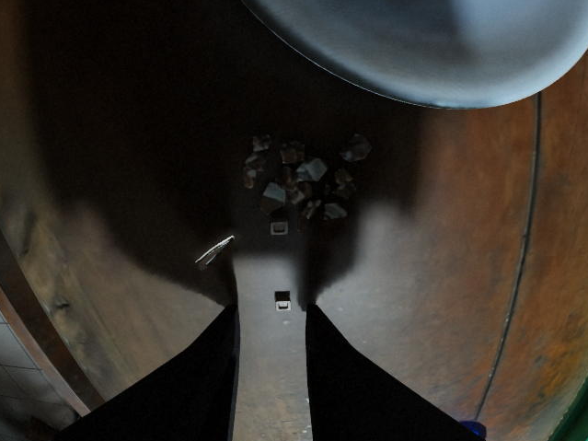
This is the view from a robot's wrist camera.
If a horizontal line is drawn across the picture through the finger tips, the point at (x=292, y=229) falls above it.
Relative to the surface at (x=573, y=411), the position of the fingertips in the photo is higher.
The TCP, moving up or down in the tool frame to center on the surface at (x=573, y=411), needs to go 13.1 cm down.
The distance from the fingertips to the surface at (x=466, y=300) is 7.3 cm.
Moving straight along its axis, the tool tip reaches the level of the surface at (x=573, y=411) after 0.6 cm.
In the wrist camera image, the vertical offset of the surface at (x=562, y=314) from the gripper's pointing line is 1.8 cm down.
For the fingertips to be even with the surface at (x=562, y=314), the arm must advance 0.6 cm.
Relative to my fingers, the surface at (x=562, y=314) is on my right.
